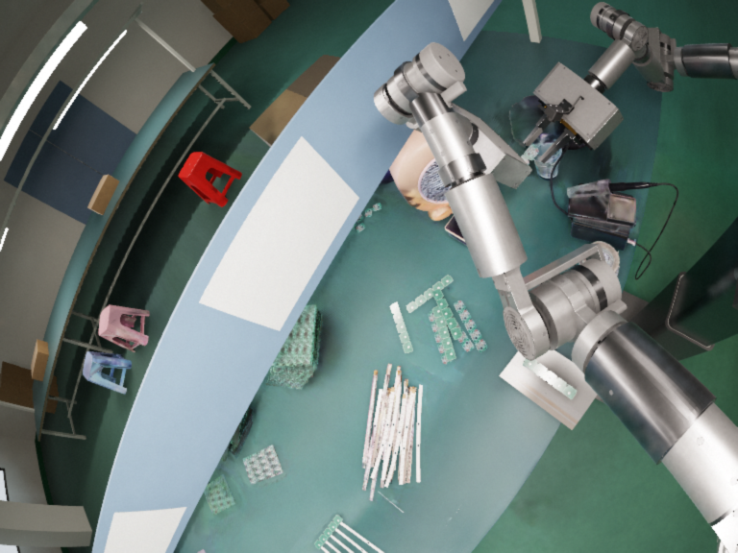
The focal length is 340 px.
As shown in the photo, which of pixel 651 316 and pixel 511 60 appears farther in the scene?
pixel 511 60

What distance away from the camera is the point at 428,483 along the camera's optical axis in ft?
2.322

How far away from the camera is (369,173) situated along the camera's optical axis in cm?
63.4

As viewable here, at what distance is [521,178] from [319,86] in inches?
13.44

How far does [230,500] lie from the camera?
36.50 inches

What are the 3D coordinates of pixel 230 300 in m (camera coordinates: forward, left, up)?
(0.504, 0.219, -0.037)

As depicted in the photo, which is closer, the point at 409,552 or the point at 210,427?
the point at 210,427

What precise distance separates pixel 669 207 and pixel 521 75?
3.470ft

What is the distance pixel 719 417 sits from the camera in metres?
0.150

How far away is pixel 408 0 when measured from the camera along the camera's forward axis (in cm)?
50.1

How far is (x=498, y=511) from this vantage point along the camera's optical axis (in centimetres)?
61.0

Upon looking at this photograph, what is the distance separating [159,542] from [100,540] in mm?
179

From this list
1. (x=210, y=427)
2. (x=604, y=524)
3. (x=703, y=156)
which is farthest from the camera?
(x=703, y=156)

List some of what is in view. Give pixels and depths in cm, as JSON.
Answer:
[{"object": "dark soldering station", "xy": [592, 234], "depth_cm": 68.6}, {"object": "rectangular board panel", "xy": [257, 471], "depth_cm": 92.2}, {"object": "white slab", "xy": [561, 367], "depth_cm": 66.3}, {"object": "soldering iron stand", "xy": [602, 200], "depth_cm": 60.5}, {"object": "green board", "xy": [460, 309], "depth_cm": 82.7}]

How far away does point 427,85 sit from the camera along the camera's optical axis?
0.321 meters

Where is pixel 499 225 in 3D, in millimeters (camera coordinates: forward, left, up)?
(330, -134, 53)

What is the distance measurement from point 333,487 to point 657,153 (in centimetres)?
216.3

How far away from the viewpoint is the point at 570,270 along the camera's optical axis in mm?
365
